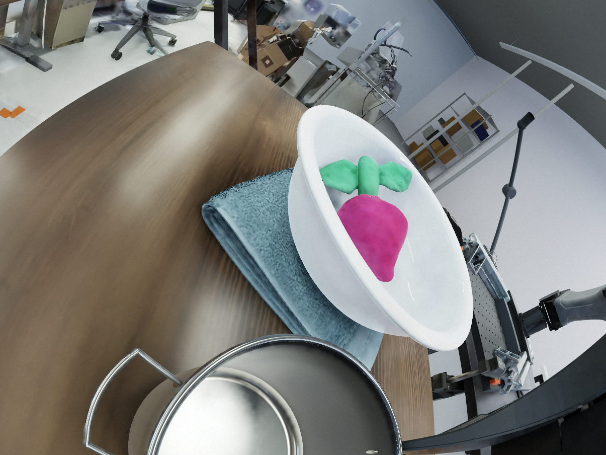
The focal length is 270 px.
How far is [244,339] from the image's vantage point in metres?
0.151

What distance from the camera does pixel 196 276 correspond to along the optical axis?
15.3 centimetres

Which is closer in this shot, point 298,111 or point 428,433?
point 428,433

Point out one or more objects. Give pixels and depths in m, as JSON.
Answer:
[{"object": "steel pot", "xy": [195, 410], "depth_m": 0.096}]

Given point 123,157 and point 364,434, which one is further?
point 123,157

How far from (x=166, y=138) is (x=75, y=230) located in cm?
11.2

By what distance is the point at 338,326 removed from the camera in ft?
0.597

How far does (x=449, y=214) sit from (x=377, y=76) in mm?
1018

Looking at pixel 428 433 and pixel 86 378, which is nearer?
pixel 86 378

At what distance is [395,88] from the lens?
117.1 centimetres

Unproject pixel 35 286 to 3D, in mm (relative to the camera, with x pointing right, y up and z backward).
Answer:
(-132, -28, -82)

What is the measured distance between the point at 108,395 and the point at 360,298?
0.136 metres

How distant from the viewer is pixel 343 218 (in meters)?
0.205

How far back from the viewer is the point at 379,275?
201 mm

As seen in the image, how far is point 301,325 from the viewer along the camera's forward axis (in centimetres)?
16.8

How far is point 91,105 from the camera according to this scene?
15.2 centimetres

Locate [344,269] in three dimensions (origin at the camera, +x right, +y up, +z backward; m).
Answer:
(0.021, -0.021, -0.130)

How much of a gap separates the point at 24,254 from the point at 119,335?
69 mm
